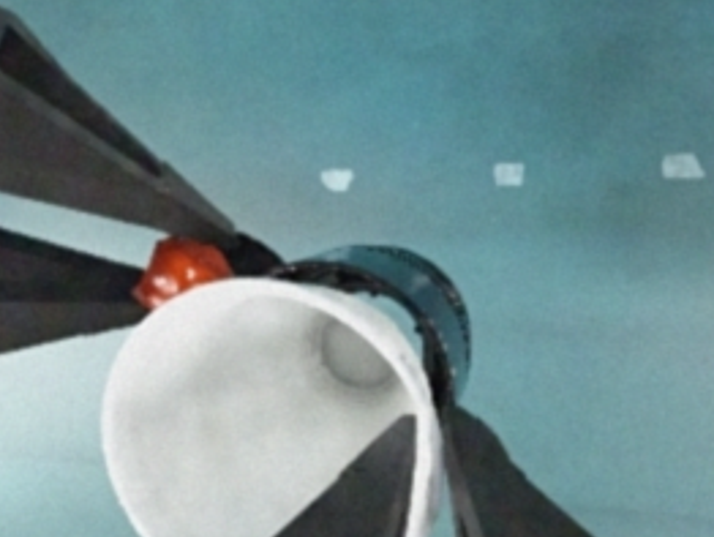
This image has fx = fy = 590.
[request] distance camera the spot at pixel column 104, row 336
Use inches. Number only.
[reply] 16
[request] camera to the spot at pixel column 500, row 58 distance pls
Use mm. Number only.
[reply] 310
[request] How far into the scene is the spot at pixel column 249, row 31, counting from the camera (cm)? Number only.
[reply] 35
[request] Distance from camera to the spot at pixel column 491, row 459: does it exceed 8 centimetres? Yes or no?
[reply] Yes
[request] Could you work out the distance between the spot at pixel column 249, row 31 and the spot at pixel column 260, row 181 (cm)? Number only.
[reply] 9
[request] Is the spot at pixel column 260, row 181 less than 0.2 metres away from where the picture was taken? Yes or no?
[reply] No
